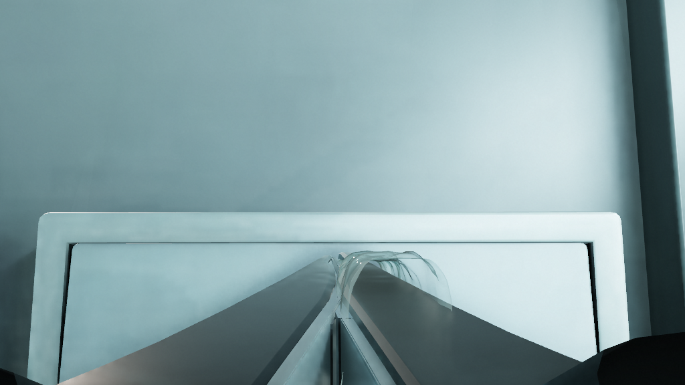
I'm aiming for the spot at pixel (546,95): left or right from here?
Right.
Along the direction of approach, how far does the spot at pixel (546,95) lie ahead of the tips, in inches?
About 1.1 in.
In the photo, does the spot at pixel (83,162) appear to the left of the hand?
Yes.
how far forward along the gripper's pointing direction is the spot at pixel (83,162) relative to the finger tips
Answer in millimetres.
About 22 mm.
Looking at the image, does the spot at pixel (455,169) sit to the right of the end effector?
Yes.
